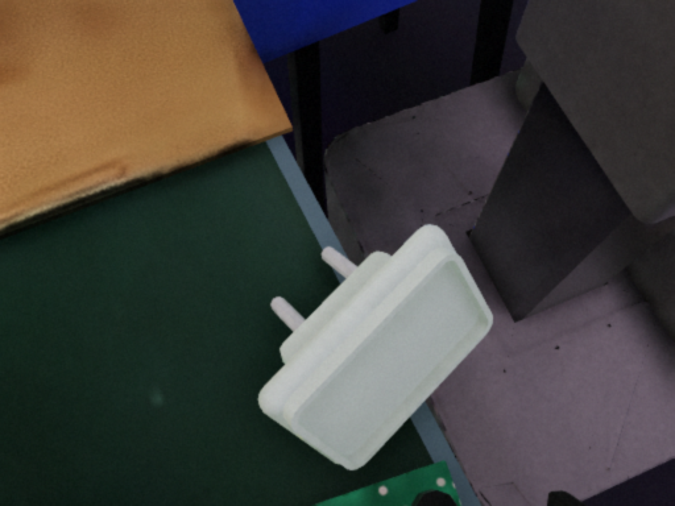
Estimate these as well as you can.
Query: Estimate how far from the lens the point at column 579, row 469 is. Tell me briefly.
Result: Close to 23.2 inches.
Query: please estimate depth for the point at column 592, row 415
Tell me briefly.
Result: 23.9 inches.
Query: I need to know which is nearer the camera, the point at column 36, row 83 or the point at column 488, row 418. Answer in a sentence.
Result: It's the point at column 36, row 83.
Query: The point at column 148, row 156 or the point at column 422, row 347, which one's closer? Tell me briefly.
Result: The point at column 422, row 347, I think.
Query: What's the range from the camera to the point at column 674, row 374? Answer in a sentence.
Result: The point at column 674, row 374 sits about 24.5 inches away.
